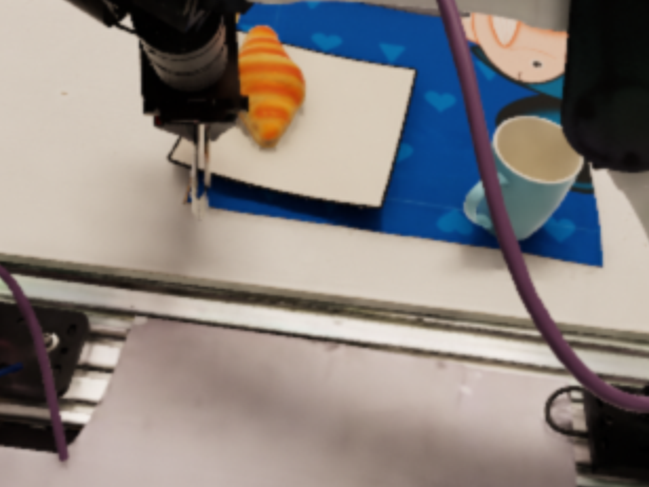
what's the real distance the spot at pixel x=43, y=188 to the spot at pixel x=378, y=176
Tell me briefly.
Answer:
Close to 13 inches.
Compute the depth of the spot at pixel x=348, y=403 in camera coordinates. Answer in a sentence.
Answer:
It's 23 inches away.
What's the camera depth reading for the spot at pixel x=378, y=176? Answer in a sentence.
Answer:
It's roughly 28 inches from the lens.
From the camera's viewpoint, is the spot at pixel x=485, y=450 closer in than the spot at pixel x=230, y=152? Yes or no?
Answer:
Yes
